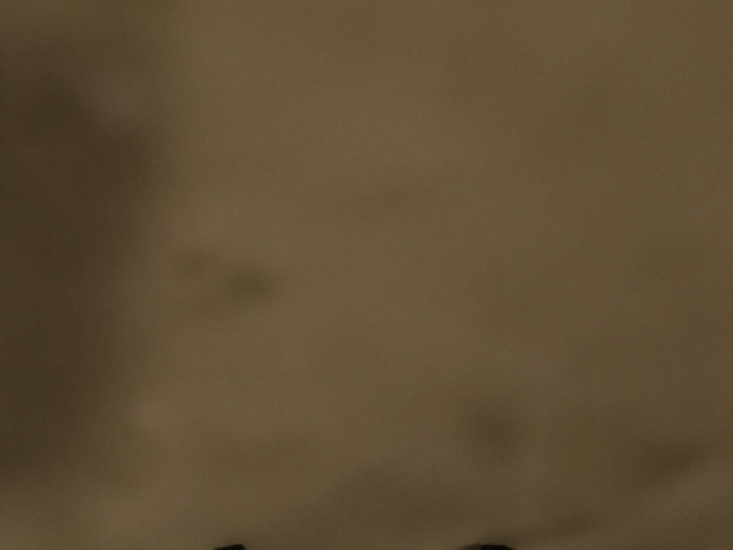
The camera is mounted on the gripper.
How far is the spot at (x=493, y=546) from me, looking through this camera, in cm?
9.3
